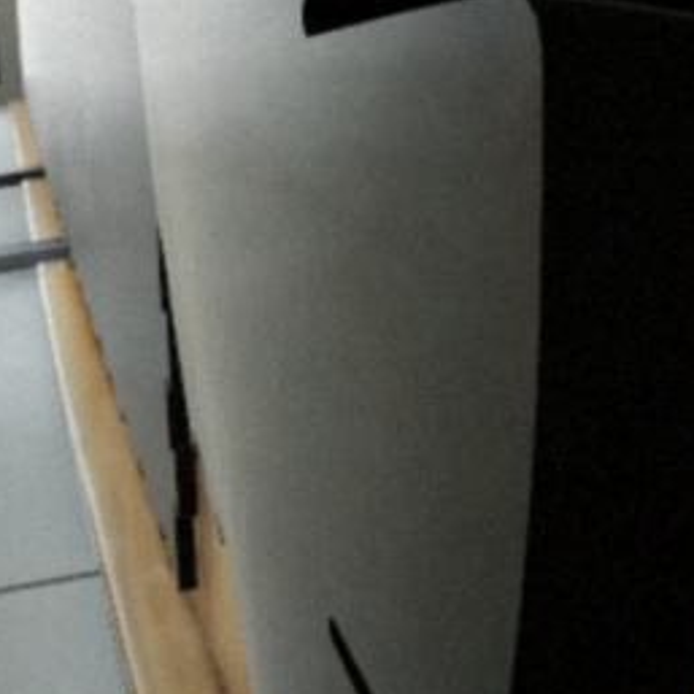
Query: Estimate how far from the lens the loose black rubber floor tile at column 398, row 533 is.
Result: roughly 7.3 cm
Query: Estimate how far from the lens point column 430, row 360 is.
Result: roughly 6.1 cm
Query: Estimate how far from the lens point column 98, row 387 is.
Result: roughly 113.0 cm
Query: Estimate how far from the lens point column 163, row 662 is.
Result: roughly 67.4 cm
Query: Estimate how far from the lens point column 74, row 568 is.
Result: roughly 79.7 cm
Query: Estimate how far from the lens point column 392, row 303 is.
Result: roughly 6.8 cm
